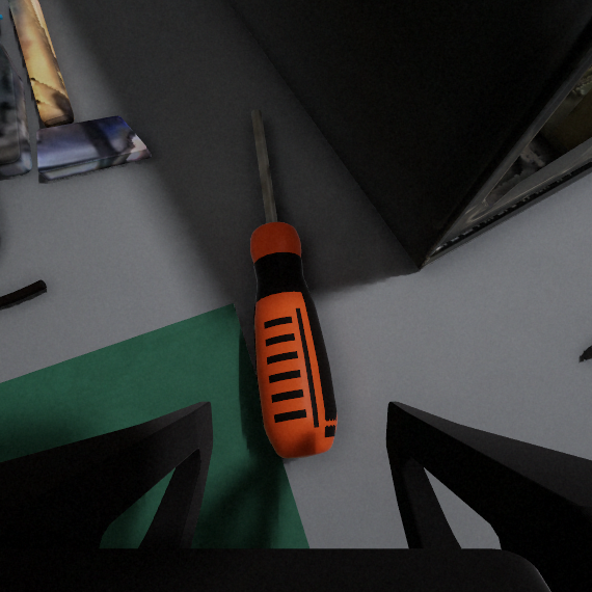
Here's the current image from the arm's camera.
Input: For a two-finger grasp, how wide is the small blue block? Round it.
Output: 3 centimeters
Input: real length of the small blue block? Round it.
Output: 5 centimeters
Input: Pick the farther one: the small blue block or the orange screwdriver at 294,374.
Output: the small blue block
